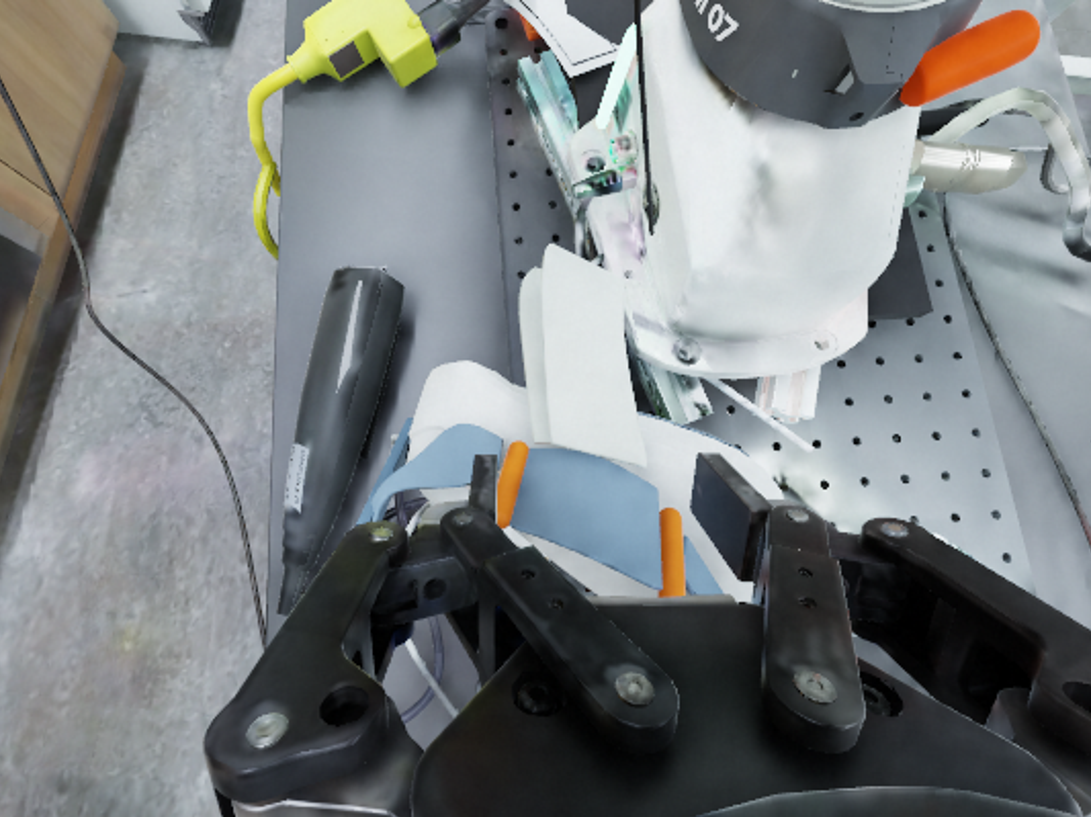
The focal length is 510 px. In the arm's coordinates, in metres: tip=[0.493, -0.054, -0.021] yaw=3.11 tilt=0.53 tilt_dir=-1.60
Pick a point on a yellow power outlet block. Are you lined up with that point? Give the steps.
Yellow power outlet block: pixel (379, 25)
Where the gripper would land: (575, 479)
Gap right in the picture ≈ -0.111 m
Gap up in the picture ≈ 0.320 m
Picture right, in the arm's axes = (cos(yaw), sin(yaw)) = (cos(3.11), sin(3.11)) = (-1.000, 0.032)
Picture up, in the arm's axes = (-sin(yaw), cos(yaw)) = (-0.032, -1.000)
Move = gap right × picture right + gap up × picture up = -0.111 × (-1.000, 0.032) + 0.320 × (-0.032, -1.000) = (0.101, -0.324) m
New position = tip + move = (0.493, -0.054) + (0.101, -0.324) = (0.594, -0.378) m
Length of the move = √(0.101² + (-0.324)²) = 0.339 m
Lined up (within 0.02 m)? 0.339 ≥ 0.02, so no
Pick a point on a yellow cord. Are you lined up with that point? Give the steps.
Yellow cord: pixel (273, 250)
Where the gripper would land: (575, 479)
Gap right in the picture ≈ -0.231 m
Gap up in the picture ≈ 0.218 m
Picture right, in the arm's axes = (cos(yaw), sin(yaw)) = (cos(3.11), sin(3.11)) = (-1.000, 0.032)
Picture up, in the arm's axes = (-sin(yaw), cos(yaw)) = (-0.032, -1.000)
Move = gap right × picture right + gap up × picture up = -0.231 × (-1.000, 0.032) + 0.218 × (-0.032, -1.000) = (0.224, -0.225) m
New position = tip + move = (0.493, -0.054) + (0.224, -0.225) = (0.717, -0.279) m
Length of the move = √(0.224² + (-0.225)²) = 0.317 m
Lined up (within 0.02 m)? 0.317 ≥ 0.02, so no
